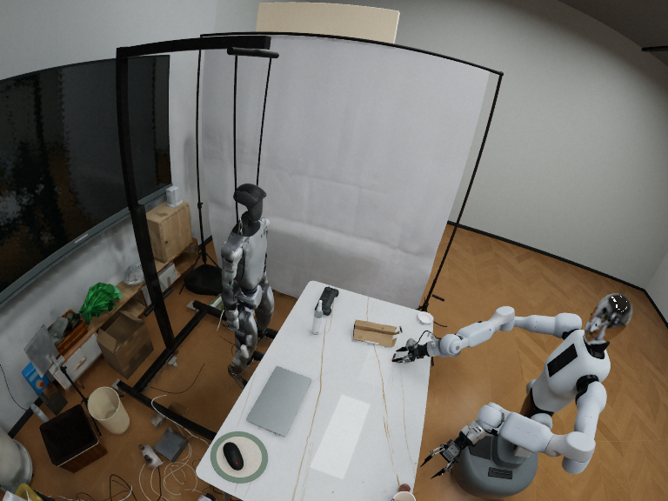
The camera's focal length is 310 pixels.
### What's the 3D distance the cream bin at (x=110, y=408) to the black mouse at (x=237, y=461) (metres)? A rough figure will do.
1.4

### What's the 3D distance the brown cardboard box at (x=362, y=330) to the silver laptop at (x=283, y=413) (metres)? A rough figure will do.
0.6

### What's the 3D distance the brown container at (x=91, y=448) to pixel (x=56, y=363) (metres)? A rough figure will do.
0.6

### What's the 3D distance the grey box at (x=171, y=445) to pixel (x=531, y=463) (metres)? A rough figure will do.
2.2

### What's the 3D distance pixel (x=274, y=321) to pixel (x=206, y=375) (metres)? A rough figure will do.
0.8

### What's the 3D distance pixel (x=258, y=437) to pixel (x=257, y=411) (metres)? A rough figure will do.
0.1

